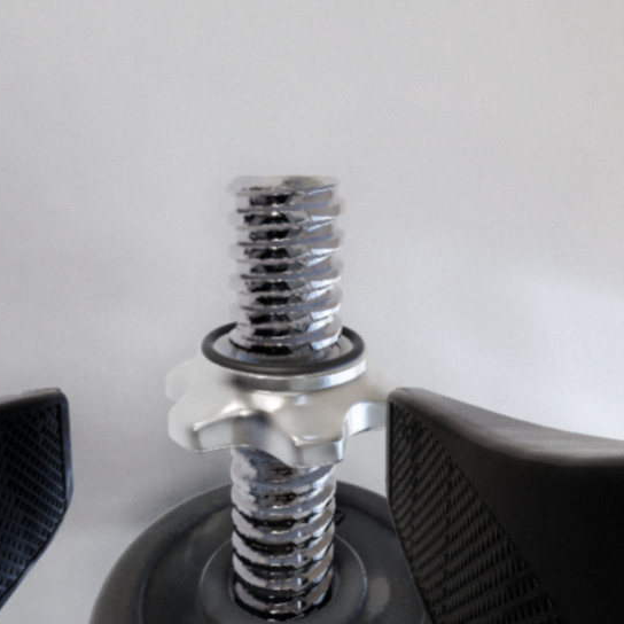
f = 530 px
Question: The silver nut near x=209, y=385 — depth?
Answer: Roughly 10.3cm.

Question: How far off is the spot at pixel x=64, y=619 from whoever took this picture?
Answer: Roughly 15.8cm.

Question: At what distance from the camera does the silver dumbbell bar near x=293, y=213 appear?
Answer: Roughly 9.5cm.

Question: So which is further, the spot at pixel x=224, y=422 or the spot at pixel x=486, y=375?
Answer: The spot at pixel x=486, y=375.

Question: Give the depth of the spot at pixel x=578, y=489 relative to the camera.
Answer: Roughly 3.4cm.

